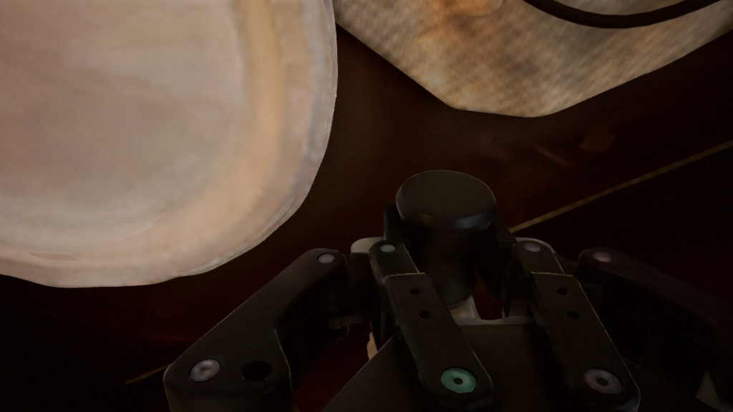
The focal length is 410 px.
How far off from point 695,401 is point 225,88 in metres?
0.178

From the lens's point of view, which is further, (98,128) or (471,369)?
(98,128)

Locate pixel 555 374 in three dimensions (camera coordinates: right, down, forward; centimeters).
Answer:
(3.6, 3.2, 7.8)

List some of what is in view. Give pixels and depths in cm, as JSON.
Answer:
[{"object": "black cord", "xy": [658, 13], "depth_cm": 11.2}]

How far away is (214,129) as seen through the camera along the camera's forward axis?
18.7 centimetres

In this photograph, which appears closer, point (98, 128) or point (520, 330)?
point (520, 330)

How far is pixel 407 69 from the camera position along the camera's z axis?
0.174m

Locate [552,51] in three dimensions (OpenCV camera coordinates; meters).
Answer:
(0.066, -0.054, 0.145)

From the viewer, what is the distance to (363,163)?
0.221 meters

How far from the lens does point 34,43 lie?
6.40 inches

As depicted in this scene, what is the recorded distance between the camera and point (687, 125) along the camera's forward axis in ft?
0.693

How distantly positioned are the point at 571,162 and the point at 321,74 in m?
0.148

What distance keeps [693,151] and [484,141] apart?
114 mm

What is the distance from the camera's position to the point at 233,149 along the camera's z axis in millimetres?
193

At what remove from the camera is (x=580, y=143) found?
0.710ft

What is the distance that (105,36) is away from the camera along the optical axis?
161 millimetres

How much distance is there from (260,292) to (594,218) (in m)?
0.205
